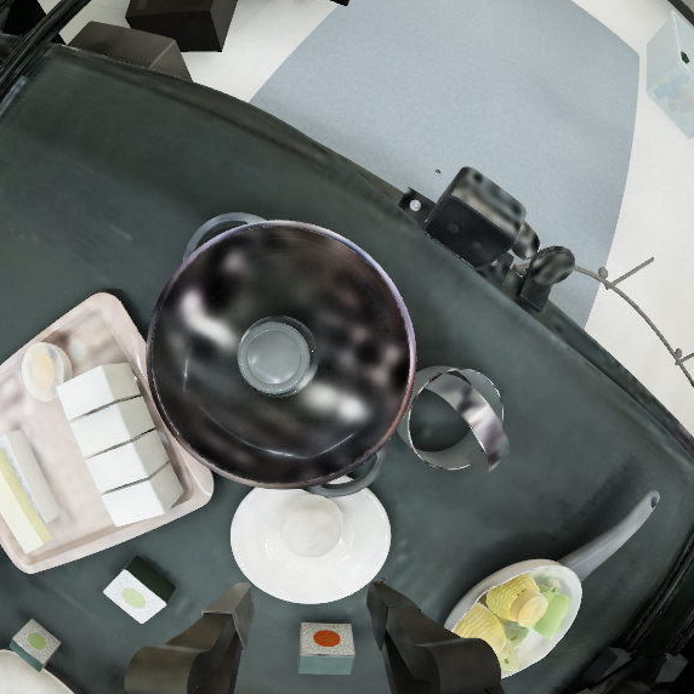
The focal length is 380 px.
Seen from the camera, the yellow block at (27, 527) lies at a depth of 0.168 m.
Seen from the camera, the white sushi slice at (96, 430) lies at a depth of 0.173 m.
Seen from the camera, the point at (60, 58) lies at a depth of 0.199 m.
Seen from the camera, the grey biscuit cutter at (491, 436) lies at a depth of 0.158 m.
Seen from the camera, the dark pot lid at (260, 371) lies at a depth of 0.134 m.
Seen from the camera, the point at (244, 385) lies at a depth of 0.149 m.
